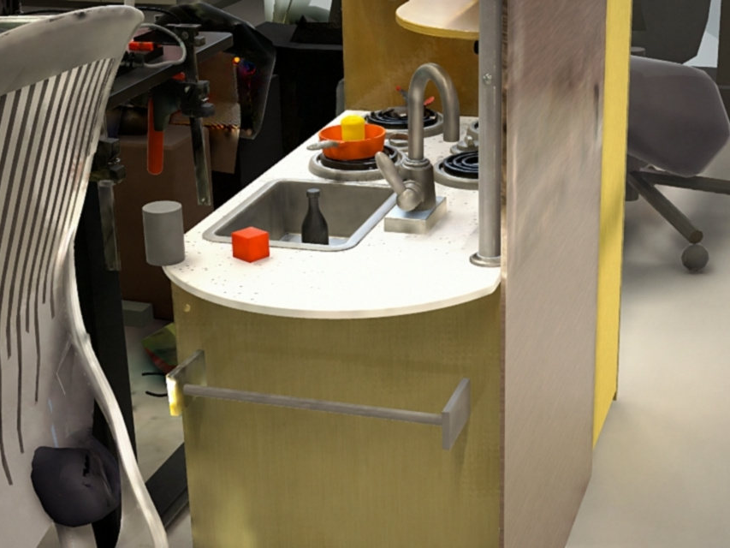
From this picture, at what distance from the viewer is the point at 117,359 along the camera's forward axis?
1.98m

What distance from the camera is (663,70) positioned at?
3.09m

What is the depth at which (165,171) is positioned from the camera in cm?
280.3

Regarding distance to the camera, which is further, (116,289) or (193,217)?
(193,217)

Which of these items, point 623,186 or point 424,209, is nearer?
point 424,209

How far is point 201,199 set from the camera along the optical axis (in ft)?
6.52

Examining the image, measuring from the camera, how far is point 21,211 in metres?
1.17

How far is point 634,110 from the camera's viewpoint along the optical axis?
121.00 inches

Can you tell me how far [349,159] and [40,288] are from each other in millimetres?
676

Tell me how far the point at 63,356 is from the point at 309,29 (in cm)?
205.0

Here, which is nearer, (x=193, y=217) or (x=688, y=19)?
(x=193, y=217)

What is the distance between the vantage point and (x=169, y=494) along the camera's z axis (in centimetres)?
219.0

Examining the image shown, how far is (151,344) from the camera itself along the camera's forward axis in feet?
9.02

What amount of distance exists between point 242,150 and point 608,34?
3.962ft

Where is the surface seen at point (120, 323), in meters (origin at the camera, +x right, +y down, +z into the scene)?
(-0.334, 0.067, 1.978)

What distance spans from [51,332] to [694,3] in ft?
7.67

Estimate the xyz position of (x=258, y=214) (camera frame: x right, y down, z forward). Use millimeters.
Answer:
(-131, -74, 1800)
